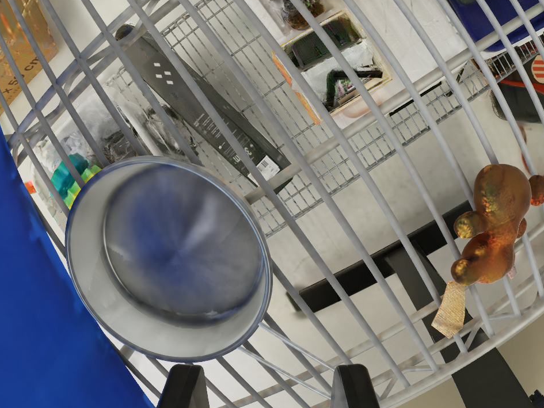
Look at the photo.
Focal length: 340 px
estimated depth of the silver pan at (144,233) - 0.163 m.
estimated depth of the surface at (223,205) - 0.156 m.
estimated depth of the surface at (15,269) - 0.132 m.
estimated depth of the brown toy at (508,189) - 0.120 m.
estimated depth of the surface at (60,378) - 0.129 m.
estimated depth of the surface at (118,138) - 0.615 m.
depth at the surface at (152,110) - 0.704 m.
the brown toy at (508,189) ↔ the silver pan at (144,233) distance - 0.169 m.
